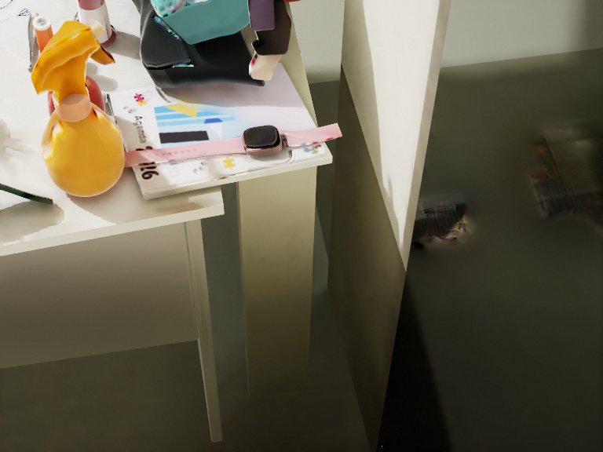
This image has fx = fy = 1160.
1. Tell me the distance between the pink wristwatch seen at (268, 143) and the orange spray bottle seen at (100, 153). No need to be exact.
approx. 0.2 metres
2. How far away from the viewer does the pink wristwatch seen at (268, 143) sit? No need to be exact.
approx. 1.2 metres
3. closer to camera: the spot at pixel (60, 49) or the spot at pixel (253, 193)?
the spot at pixel (60, 49)
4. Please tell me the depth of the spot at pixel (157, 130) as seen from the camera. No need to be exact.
approx. 1.3 metres
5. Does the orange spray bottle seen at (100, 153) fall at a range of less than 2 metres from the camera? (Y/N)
Y
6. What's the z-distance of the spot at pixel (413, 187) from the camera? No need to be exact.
approx. 1.2 metres
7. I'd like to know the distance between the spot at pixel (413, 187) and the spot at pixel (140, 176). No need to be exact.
approx. 0.3 metres
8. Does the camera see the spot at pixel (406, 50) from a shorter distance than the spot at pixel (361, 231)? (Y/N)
Y
